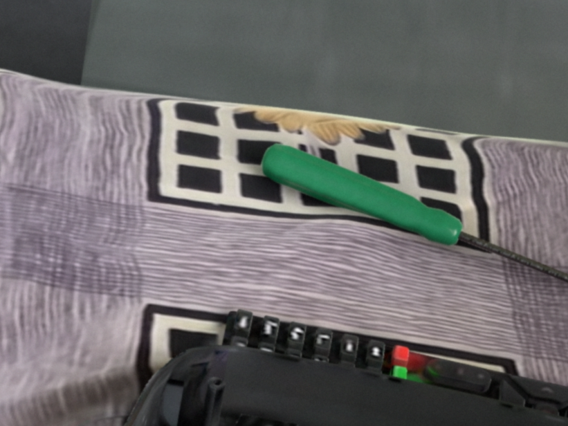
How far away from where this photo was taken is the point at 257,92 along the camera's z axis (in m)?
2.103

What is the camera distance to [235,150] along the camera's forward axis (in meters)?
0.738

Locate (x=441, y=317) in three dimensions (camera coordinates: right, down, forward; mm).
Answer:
(53, 35, 682)

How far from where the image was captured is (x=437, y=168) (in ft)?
2.470

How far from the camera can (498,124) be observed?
2133 mm

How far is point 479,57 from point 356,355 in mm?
1612

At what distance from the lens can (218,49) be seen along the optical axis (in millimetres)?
2158

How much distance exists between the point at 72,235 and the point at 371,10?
1630 millimetres

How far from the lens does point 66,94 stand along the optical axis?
0.748 meters

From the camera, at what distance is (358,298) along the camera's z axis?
68.1 centimetres

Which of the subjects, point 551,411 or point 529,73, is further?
point 529,73

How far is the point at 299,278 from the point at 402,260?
42 mm

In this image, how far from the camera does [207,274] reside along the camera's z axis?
673mm

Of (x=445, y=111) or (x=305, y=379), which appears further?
(x=445, y=111)

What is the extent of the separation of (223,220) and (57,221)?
0.059 m

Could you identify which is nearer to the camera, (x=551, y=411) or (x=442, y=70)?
(x=551, y=411)

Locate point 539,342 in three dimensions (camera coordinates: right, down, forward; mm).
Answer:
(86, 44, 682)
